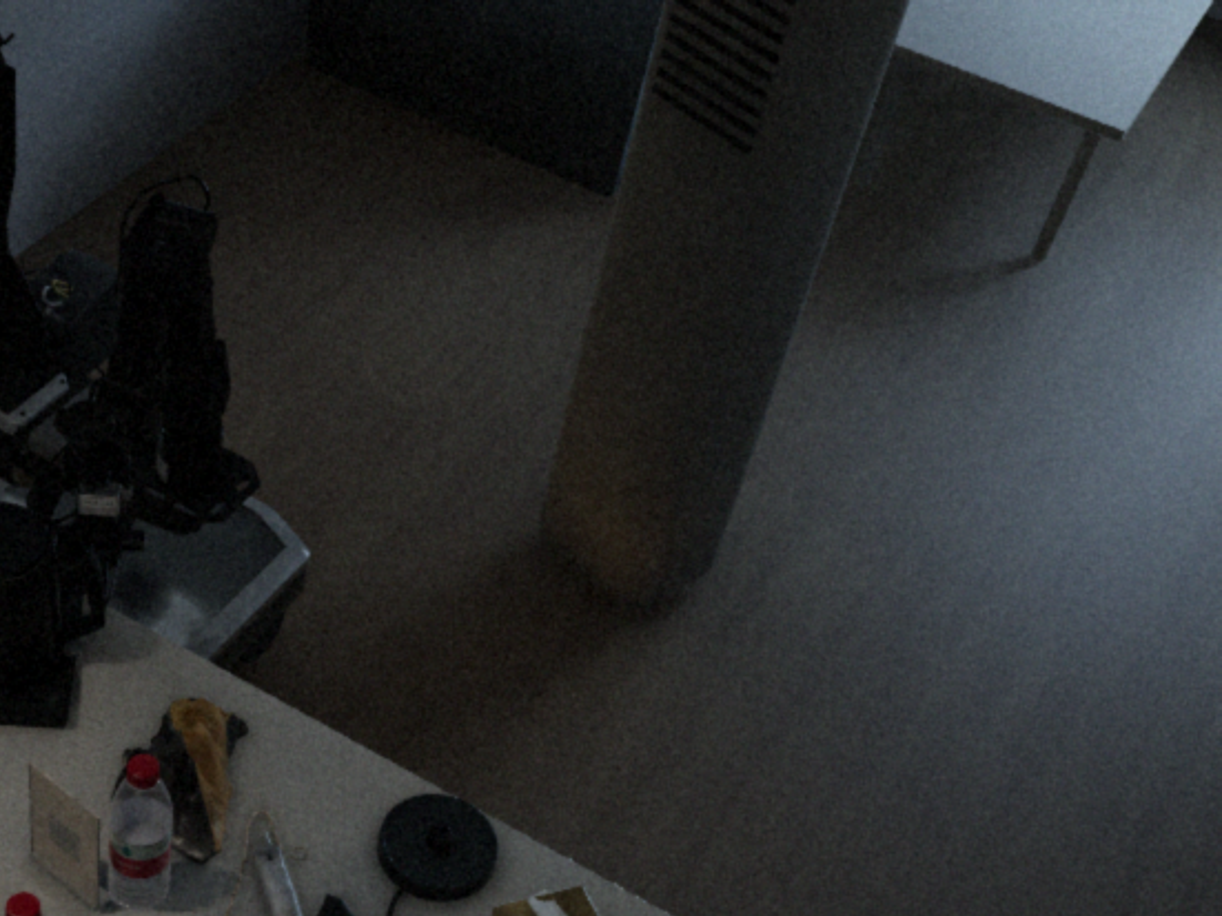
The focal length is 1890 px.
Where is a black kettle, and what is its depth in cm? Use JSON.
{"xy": [3, 639], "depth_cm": 207.9}
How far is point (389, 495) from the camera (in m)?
3.700
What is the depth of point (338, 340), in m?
4.015
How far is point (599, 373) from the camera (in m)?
3.277
